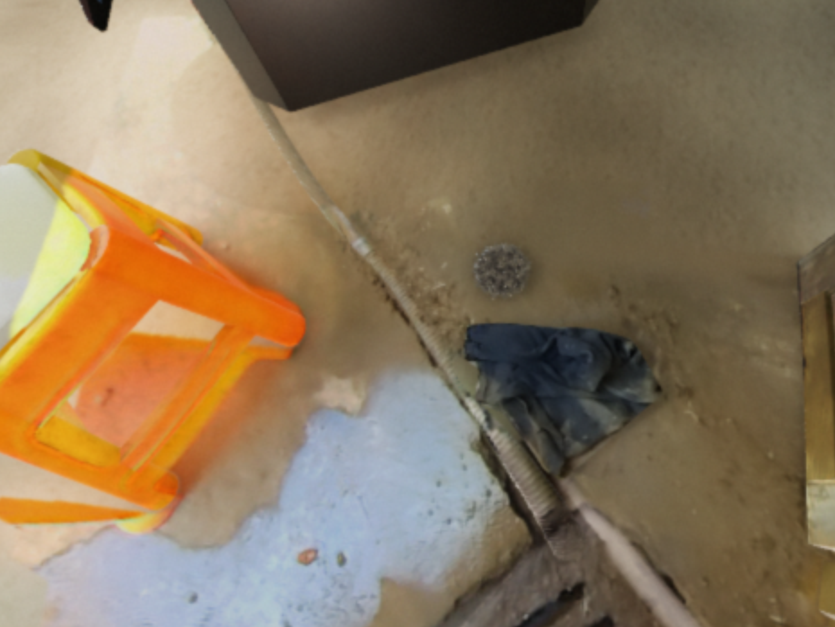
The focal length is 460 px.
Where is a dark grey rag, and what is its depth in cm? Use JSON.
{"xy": [553, 385], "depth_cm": 52.4}
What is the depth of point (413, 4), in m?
0.64
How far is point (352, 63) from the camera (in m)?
0.70
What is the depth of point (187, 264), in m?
0.47
